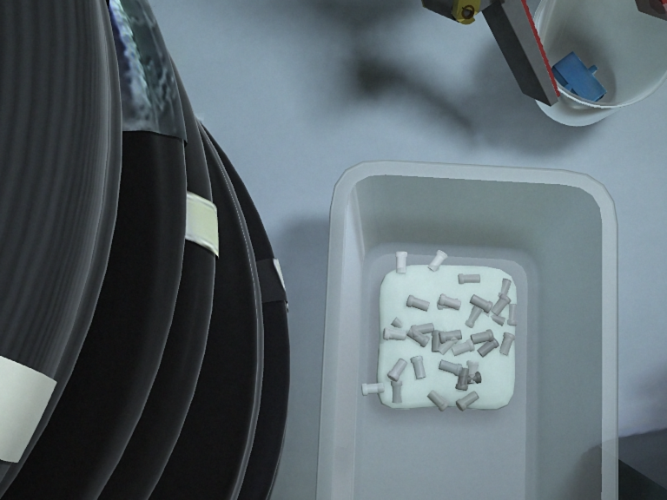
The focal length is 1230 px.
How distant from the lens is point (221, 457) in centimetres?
39.1

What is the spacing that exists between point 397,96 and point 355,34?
0.038 m

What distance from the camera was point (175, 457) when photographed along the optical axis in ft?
1.276

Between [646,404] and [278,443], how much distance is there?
19.6 centimetres

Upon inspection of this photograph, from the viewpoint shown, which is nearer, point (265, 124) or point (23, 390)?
point (23, 390)

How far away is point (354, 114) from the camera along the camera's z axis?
0.602 m

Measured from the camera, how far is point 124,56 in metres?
0.329

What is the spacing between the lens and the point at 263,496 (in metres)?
0.481

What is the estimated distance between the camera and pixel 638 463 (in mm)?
522

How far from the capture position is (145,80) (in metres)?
0.334

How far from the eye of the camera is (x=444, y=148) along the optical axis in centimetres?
60.1

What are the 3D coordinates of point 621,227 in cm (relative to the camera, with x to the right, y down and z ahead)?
(14.0, -1.1, 59.8)

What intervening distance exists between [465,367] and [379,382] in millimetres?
40

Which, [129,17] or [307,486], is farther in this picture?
[307,486]

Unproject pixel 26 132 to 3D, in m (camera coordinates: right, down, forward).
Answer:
(-0.058, -0.022, 0.232)

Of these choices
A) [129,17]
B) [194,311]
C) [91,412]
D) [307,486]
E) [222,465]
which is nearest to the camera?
[91,412]

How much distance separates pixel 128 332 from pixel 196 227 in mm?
61

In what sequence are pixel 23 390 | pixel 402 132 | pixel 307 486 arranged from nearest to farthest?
pixel 23 390 < pixel 307 486 < pixel 402 132

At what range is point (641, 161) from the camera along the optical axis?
60.5cm

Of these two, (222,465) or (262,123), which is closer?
(222,465)

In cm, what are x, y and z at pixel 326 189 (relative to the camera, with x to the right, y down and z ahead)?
(-0.4, -2.9, 59.4)

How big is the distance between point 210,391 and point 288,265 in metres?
0.196
